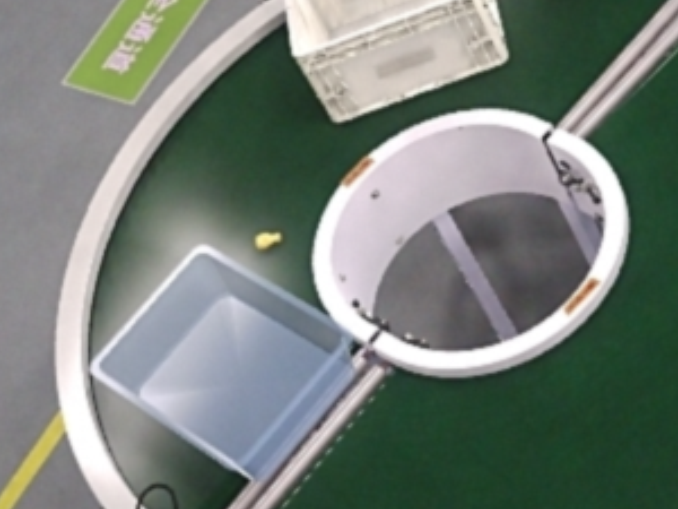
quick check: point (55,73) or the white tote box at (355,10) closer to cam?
the white tote box at (355,10)
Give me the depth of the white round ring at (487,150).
4.5m
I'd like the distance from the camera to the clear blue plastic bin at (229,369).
4.3m
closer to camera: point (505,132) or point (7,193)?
point (505,132)
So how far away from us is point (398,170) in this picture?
4.5m
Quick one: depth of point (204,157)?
4.7m
